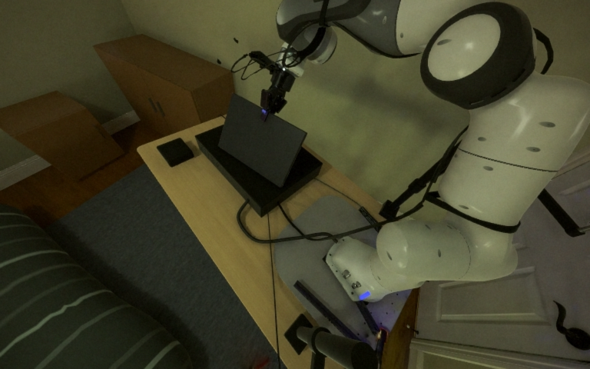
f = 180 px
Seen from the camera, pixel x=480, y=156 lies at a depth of 0.263 metres.
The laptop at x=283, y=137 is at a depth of 0.657 metres.
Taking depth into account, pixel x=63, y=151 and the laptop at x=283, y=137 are 2.014 metres apart.
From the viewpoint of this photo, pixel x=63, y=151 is 1.485 metres away.
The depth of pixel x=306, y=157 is 0.840 metres.
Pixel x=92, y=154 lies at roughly 1.660 metres from the camera.
